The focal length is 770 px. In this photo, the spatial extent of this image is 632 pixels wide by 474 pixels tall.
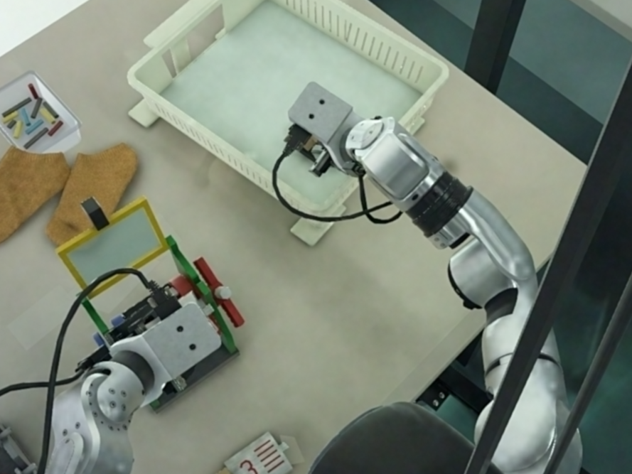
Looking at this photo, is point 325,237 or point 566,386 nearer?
point 325,237

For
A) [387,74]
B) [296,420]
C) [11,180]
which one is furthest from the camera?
[387,74]

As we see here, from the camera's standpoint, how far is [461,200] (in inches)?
28.78

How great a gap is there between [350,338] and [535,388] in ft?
1.146

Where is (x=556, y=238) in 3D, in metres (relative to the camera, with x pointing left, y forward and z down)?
(-0.320, 1.019, 0.002)

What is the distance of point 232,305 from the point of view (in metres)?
0.895

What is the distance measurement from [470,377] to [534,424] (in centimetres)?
115.7

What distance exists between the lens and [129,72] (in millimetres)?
1013

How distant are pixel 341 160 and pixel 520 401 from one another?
34.2 cm

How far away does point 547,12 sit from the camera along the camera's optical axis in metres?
2.240

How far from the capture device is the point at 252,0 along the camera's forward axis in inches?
44.63

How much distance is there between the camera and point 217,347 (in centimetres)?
70.9

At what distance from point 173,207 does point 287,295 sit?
0.202 m

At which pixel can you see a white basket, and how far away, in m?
(221, 112), 1.061 m

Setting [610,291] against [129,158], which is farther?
[610,291]

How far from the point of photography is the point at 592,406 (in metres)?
1.712

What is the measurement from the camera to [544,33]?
2.203m

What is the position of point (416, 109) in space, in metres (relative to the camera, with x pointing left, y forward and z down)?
(-0.128, 0.983, -0.163)
